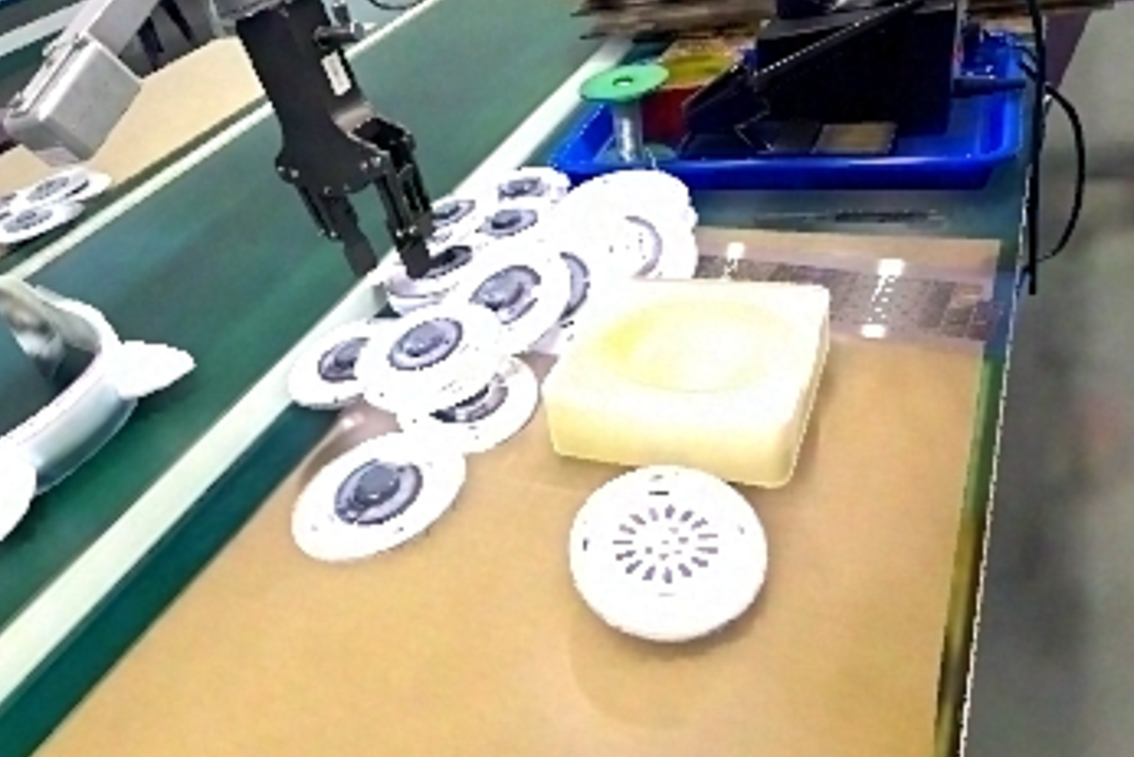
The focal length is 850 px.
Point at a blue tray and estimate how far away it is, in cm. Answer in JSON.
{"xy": [991, 129], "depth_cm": 61.6}
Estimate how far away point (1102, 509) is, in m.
1.18
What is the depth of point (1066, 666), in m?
1.02
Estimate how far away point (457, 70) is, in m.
1.05
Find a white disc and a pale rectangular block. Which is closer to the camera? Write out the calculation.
White disc: at (689, 552), depth: about 36.7 cm
Pale rectangular block: at (739, 358), depth: about 44.8 cm
Comparison: 36.7 < 44.8
Answer: white disc
